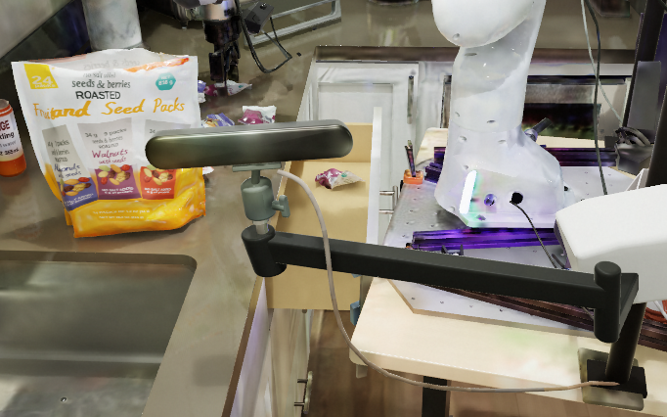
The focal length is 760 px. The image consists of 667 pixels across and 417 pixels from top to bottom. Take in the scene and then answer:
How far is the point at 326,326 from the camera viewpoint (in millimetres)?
2420

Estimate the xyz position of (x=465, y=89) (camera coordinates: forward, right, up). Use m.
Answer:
(1.097, 0.190, 0.172)

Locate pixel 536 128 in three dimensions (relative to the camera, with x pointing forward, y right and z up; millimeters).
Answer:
(1309, 352, 138)

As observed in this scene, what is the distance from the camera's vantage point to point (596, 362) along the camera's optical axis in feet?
3.174

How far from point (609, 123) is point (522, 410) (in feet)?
2.713

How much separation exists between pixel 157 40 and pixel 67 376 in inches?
41.15

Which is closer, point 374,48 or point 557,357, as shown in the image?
point 557,357

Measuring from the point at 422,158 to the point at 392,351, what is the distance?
54.2 centimetres

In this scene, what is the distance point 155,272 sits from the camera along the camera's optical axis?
120.5cm

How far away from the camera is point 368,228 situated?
4.300ft

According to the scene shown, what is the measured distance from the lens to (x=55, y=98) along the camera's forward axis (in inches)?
44.22

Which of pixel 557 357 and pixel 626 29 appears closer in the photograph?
pixel 557 357

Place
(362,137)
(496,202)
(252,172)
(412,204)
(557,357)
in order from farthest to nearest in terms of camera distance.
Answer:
1. (362,137)
2. (412,204)
3. (496,202)
4. (557,357)
5. (252,172)

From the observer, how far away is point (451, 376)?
986 mm

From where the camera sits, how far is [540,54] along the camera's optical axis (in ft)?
6.385

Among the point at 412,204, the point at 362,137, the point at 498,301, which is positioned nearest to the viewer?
the point at 498,301

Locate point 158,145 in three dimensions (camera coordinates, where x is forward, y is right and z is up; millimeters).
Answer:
(648, -148, 53)

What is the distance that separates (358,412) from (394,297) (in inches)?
43.02

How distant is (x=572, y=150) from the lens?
1.395m

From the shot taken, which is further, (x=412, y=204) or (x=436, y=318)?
(x=412, y=204)

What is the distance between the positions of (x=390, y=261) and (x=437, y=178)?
701mm

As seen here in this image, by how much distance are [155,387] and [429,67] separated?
1320 millimetres

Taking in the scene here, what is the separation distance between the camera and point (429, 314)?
41.92 inches
